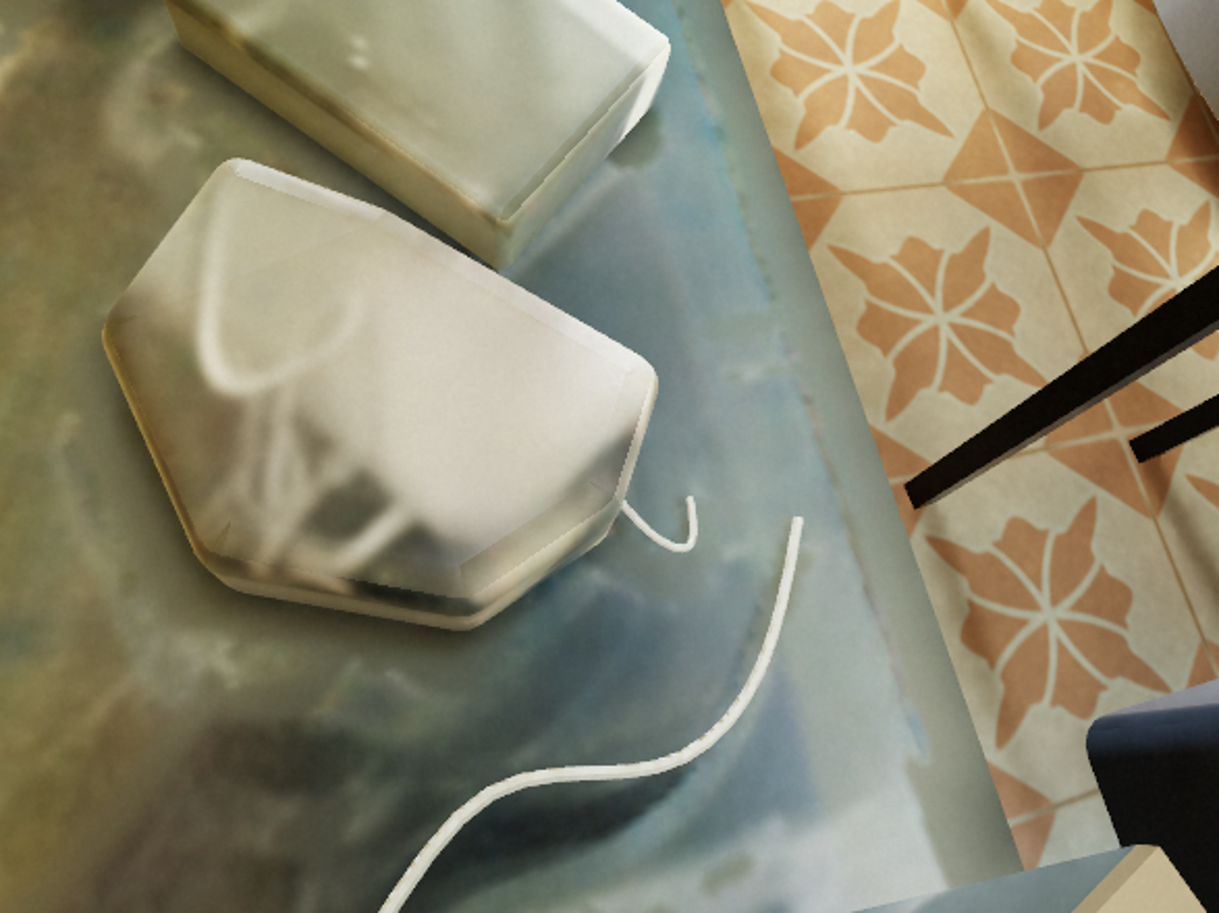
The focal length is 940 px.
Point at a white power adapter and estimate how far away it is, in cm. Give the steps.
Pixel: (422, 453)
Endpoints: (124, 292), (581, 555)
Apparent size = √((581 − 124)² + (555 − 292)²) = 527 px
Actual size ≈ 17.3 cm
Depth = focal length × actual size / apparent size = 940 × 17.3 / 527 = 30.9 cm
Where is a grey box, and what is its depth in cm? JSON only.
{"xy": [476, 19], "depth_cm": 38.8}
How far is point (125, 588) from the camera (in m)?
0.318
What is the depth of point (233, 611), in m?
0.324
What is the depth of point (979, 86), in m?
1.068
